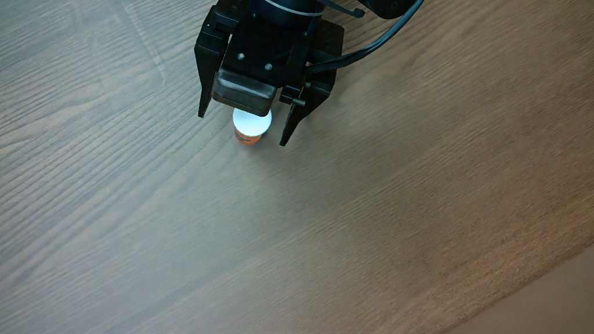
what is distance of the surface at 97,24 to the camera
I need it in mm. Format: JSON
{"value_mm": 808}

What depth would a depth sensor at the camera report for the surface at 125,243, in mm? Format: JSON
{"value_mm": 801}

Can you tell how far the surface at 503,235 is from the camera, in mm? Format: JSON
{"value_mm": 834}

What is the distance between the camera and the surface at 62,101, in mm? Format: JSON
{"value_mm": 802}

Estimate how far from the lens the surface at 84,55 is. I need it in mm. Format: JSON
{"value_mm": 805}

How far off is the surface at 162,44 from whoever took this picture, in mm? Format: JSON
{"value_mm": 812}

